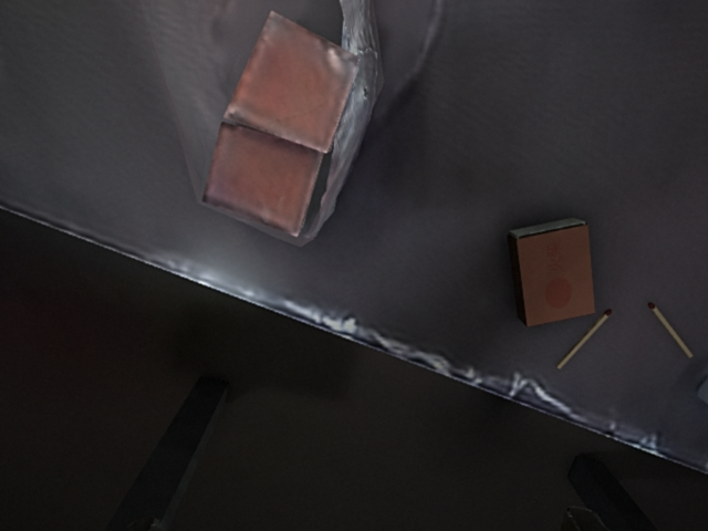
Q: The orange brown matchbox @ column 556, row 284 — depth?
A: Approx. 228 millimeters.
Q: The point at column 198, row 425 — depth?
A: Approx. 589 millimeters.
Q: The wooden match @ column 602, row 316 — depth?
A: Approx. 247 millimeters.
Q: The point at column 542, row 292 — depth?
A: Approx. 229 millimeters.
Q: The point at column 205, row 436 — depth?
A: Approx. 593 millimeters.
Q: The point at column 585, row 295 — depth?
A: Approx. 230 millimeters.
